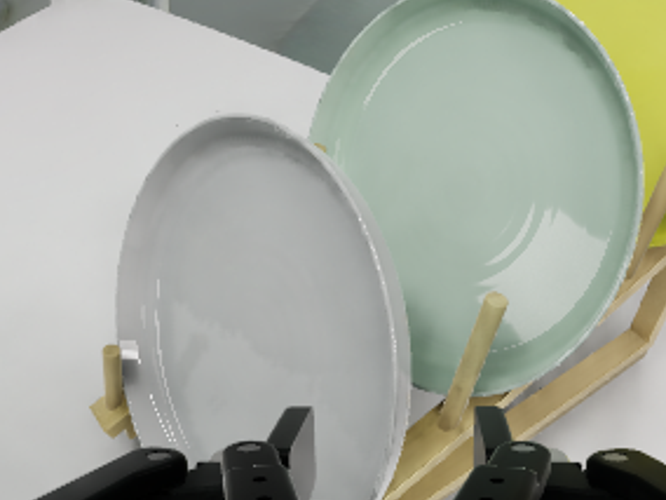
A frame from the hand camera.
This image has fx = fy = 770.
### How far does the camera sit from the point at [413, 362] (mm)? Answer in JSON.
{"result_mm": 351}

### I want to know how far the point at [437, 146] is from the camera. Answer in mm. Answer in JSON.
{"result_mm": 346}

### How far back from the lens is the point at [622, 111] (mm)? Answer in JSON.
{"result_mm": 276}

### Now determine: the point at [573, 437] or the point at [540, 80], which is farther from the camera? Answer in JSON.
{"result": "point at [573, 437]"}

